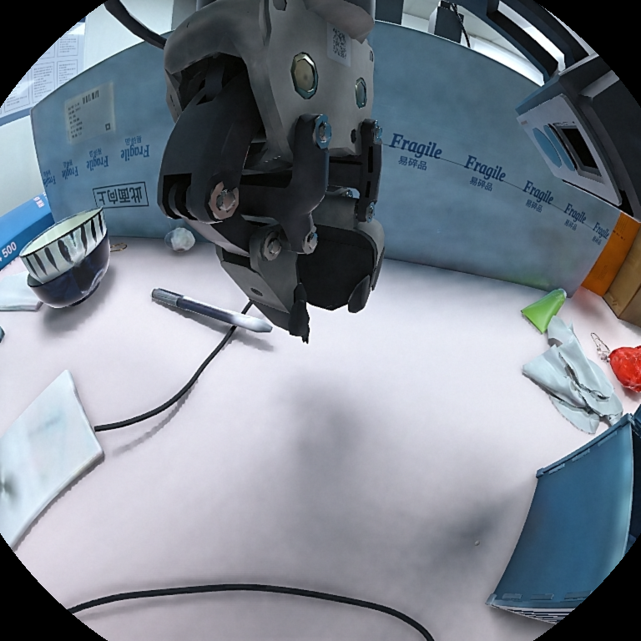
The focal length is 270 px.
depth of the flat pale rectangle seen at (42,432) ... 104 millimeters
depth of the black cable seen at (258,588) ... 77 millimeters
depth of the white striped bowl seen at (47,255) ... 143 millimeters
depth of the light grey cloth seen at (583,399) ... 167 millimeters
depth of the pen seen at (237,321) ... 194 millimeters
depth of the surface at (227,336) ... 197 millimeters
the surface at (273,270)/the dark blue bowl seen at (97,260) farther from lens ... The dark blue bowl seen at (97,260)
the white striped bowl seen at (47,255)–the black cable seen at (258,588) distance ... 295 millimeters
